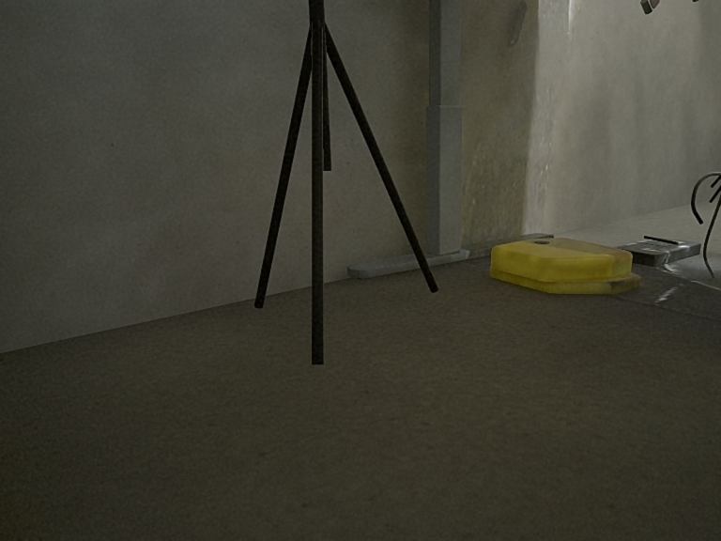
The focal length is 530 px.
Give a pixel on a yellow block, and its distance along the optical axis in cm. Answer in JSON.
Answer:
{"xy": [559, 257], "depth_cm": 106.7}

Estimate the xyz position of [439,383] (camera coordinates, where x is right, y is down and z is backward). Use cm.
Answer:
(10.7, 15.2, -71.2)

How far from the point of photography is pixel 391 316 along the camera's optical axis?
979 mm

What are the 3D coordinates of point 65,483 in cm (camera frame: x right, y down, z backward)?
(-29.4, 21.2, -52.9)

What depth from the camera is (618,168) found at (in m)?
1.859

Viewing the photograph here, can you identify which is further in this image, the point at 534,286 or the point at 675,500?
the point at 534,286

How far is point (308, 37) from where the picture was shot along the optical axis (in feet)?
2.873

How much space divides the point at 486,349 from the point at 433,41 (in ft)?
2.486

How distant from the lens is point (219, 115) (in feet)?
3.307

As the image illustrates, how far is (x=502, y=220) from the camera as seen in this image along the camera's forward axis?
60.89 inches

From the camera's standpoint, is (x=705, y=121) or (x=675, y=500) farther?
(x=705, y=121)

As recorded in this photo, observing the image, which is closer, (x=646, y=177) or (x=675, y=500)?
(x=675, y=500)

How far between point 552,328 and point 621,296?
0.834 ft

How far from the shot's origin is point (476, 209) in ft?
4.833

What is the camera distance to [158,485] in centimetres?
52.1

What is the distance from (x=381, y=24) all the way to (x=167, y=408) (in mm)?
931

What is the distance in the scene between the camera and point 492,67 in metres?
1.409

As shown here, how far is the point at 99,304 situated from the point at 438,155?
2.600 ft
